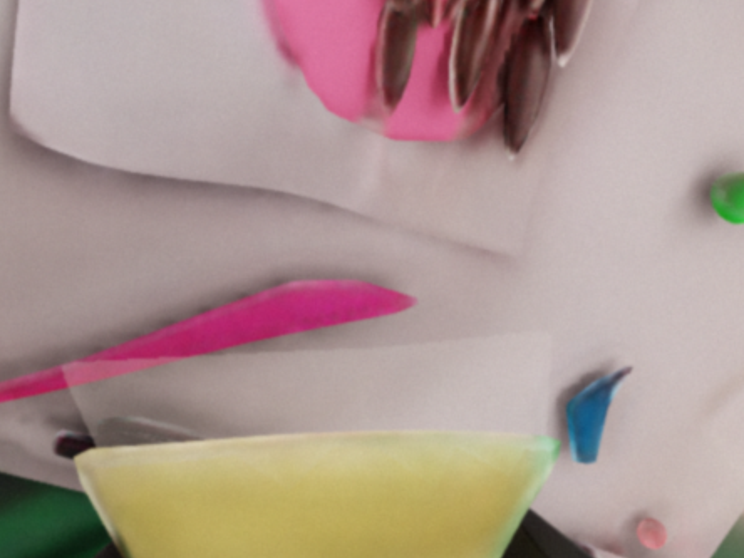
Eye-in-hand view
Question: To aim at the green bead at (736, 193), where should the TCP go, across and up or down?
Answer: Right: 3.1 in, then up: 1.7 in.

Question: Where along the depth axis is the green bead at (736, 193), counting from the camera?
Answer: 5.2 in.

